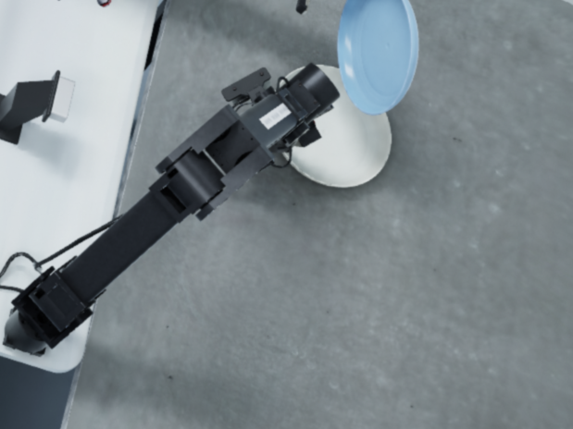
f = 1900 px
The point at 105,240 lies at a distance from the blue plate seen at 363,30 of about 0.61 meters.
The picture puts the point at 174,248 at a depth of 2.64 meters.
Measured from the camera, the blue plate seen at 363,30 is 2.75 meters away.
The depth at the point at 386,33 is 2.70 meters.
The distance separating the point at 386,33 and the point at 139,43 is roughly 0.36 meters.
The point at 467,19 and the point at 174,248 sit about 0.69 meters from each other.
